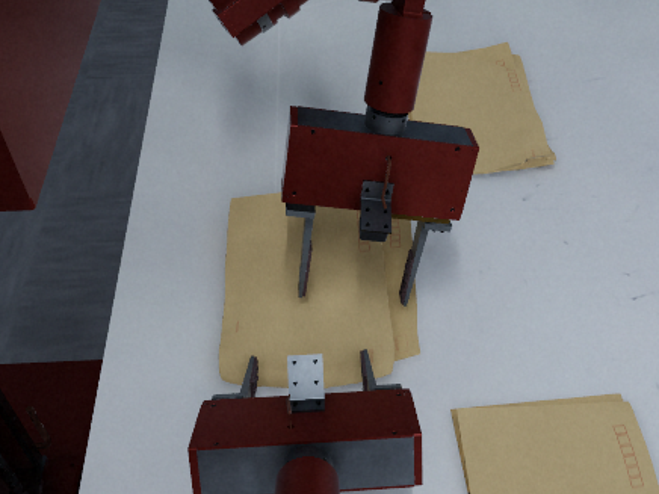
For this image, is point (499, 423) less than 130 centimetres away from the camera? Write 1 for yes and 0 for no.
1

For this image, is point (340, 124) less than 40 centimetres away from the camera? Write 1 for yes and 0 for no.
0

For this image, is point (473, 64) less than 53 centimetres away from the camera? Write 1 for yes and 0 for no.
0

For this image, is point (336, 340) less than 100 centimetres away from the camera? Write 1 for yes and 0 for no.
1

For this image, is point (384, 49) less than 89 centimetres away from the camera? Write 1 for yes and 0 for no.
1

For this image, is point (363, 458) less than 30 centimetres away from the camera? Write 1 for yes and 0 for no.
0

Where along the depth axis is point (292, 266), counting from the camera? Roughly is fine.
Roughly 79 centimetres.

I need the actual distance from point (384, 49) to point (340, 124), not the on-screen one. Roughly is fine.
8 centimetres

